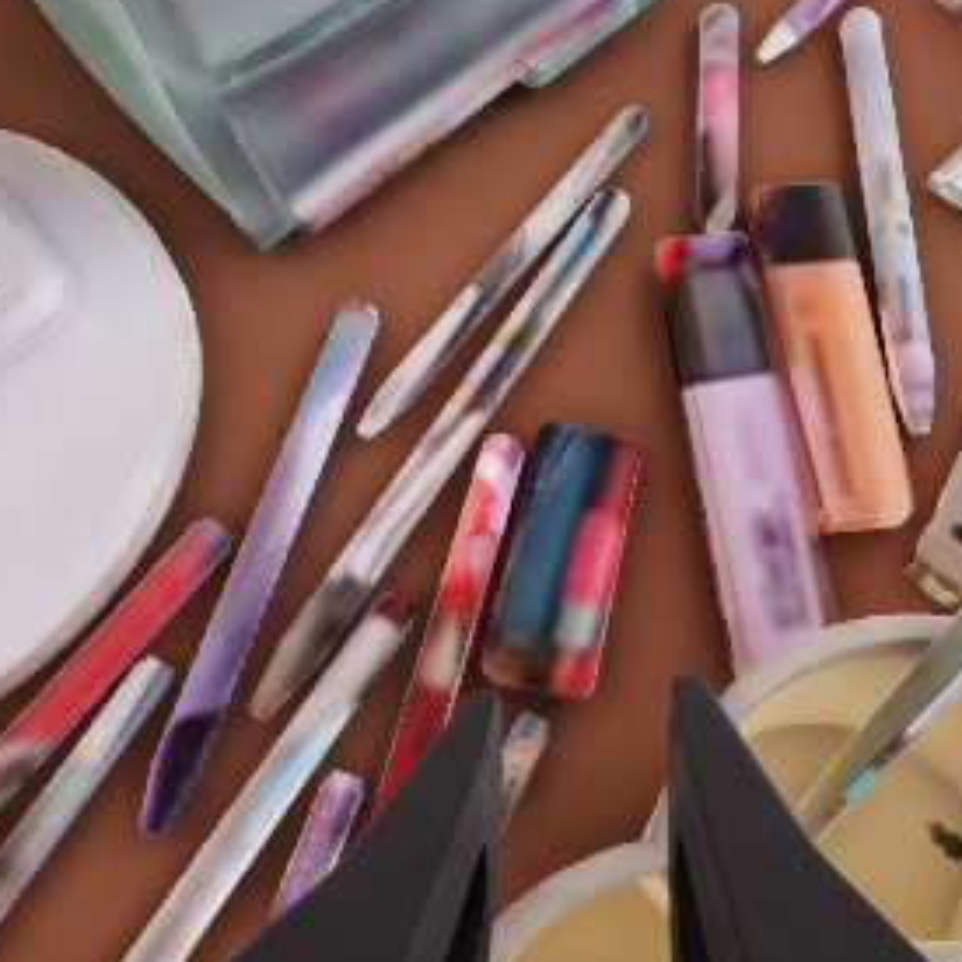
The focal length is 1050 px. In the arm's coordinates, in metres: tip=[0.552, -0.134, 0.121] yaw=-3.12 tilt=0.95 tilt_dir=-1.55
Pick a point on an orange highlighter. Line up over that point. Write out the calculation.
Orange highlighter: at (837, 439)
Where the gripper would land: (586, 822)
Gap right in the picture: about 0.057 m
Gap up in the picture: about 0.086 m
Picture right, in the arm's axes = (cos(yaw), sin(yaw)) = (cos(-3.12), sin(-3.12)) = (-1.000, -0.022)
Picture up, in the arm's axes = (-sin(yaw), cos(yaw)) = (0.022, -1.000)
Move = gap right * picture right + gap up * picture up = 0.057 * (-1.000, -0.022) + 0.086 * (0.022, -1.000) = (-0.055, -0.087) m
Target = tip + move = (0.552, -0.134) + (-0.055, -0.087) = (0.497, -0.221) m
Distance to move = sqrt((-0.055)^2 + (-0.087)^2) = 0.103 m
Lined up before the move (within 0.02 m)? 0.103 >= 0.02, so no
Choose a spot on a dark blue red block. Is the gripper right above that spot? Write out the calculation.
Dark blue red block: at (571, 603)
Where the gripper would land: (586, 822)
Gap right in the picture: about -0.004 m
Gap up in the picture: about 0.044 m
Picture right, in the arm's axes = (cos(yaw), sin(yaw)) = (cos(-3.12), sin(-3.12)) = (-1.000, -0.022)
Picture up, in the arm's axes = (-sin(yaw), cos(yaw)) = (0.022, -1.000)
Move = gap right * picture right + gap up * picture up = -0.004 * (-1.000, -0.022) + 0.044 * (0.022, -1.000) = (0.005, -0.044) m
Target = tip + move = (0.552, -0.134) + (0.005, -0.044) = (0.557, -0.178) m
Distance to move = sqrt(0.005^2 + (-0.044)^2) = 0.044 m
Lined up (within 0.02 m)? 0.044 >= 0.02, so no
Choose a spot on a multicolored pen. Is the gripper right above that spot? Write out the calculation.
Multicolored pen: at (519, 334)
Where the gripper would land: (586, 822)
Gap right in the picture: about -0.021 m
Gap up in the picture: about 0.113 m
Picture right, in the arm's axes = (cos(yaw), sin(yaw)) = (cos(-3.12), sin(-3.12)) = (-1.000, -0.022)
Picture up, in the arm's axes = (-sin(yaw), cos(yaw)) = (0.022, -1.000)
Move = gap right * picture right + gap up * picture up = -0.021 * (-1.000, -0.022) + 0.113 * (0.022, -1.000) = (0.023, -0.113) m
Target = tip + move = (0.552, -0.134) + (0.023, -0.113) = (0.575, -0.247) m
Distance to move = sqrt(0.023^2 + (-0.113)^2) = 0.115 m
Lined up (within 0.02 m)? 0.115 >= 0.02, so no
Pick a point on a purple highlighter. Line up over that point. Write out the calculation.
Purple highlighter: at (711, 278)
Where the gripper would land: (586, 822)
Gap right in the picture: about 0.028 m
Gap up in the picture: about 0.130 m
Picture right, in the arm's axes = (cos(yaw), sin(yaw)) = (cos(-3.12), sin(-3.12)) = (-1.000, -0.022)
Picture up, in the arm's axes = (-sin(yaw), cos(yaw)) = (0.022, -1.000)
Move = gap right * picture right + gap up * picture up = 0.028 * (-1.000, -0.022) + 0.130 * (0.022, -1.000) = (-0.025, -0.131) m
Target = tip + move = (0.552, -0.134) + (-0.025, -0.131) = (0.527, -0.265) m
Distance to move = sqrt((-0.025)^2 + (-0.131)^2) = 0.133 m
Lined up before the move (within 0.02 m)? 0.133 >= 0.02, so no
